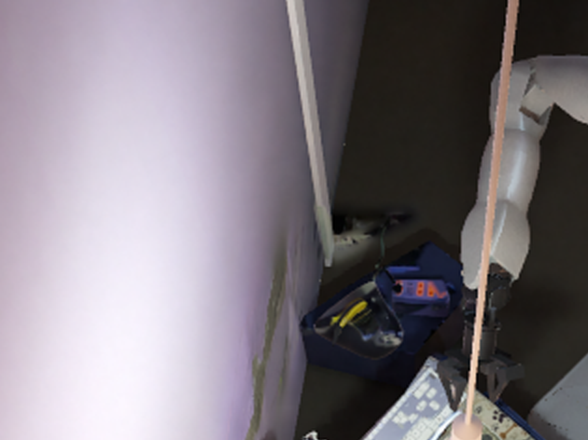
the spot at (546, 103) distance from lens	6.8 feet
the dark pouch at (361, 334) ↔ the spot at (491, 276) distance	2.6 feet
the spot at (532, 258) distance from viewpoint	10.1 feet
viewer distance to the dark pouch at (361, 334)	8.7 feet
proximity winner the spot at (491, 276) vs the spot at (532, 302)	The spot at (491, 276)
